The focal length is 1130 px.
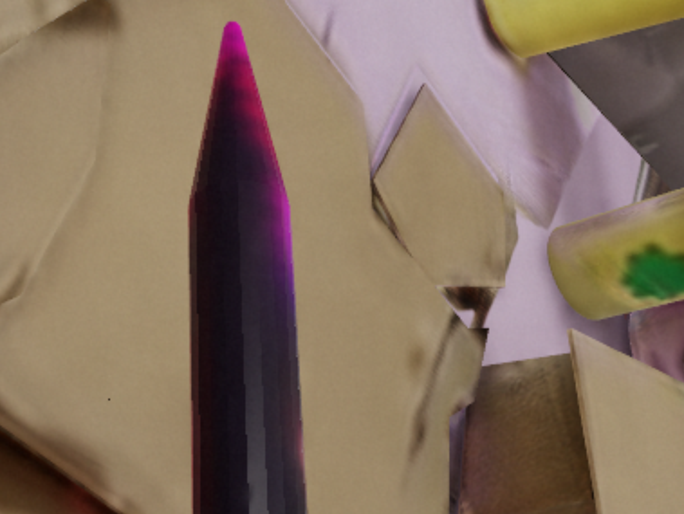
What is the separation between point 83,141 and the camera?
356mm

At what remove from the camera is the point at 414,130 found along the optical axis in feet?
1.741

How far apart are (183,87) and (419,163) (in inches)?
5.94

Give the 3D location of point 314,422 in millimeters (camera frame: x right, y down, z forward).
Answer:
(-10, 59, 404)

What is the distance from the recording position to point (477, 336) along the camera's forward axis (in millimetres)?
511

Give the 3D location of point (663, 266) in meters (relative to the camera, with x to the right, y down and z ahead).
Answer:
(0.155, 0.005, 0.575)

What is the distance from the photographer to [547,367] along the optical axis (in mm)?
478

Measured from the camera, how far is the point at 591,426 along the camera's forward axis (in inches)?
16.80

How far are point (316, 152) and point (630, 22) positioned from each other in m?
0.234

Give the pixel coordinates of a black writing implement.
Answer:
[233,495]

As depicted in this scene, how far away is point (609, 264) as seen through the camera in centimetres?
58.7

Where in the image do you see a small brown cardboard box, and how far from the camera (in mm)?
(645, 468), 448 mm

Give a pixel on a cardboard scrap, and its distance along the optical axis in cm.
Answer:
(434, 201), 52.8 cm

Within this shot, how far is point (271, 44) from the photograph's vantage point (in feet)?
1.519

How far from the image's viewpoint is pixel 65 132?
1.150ft
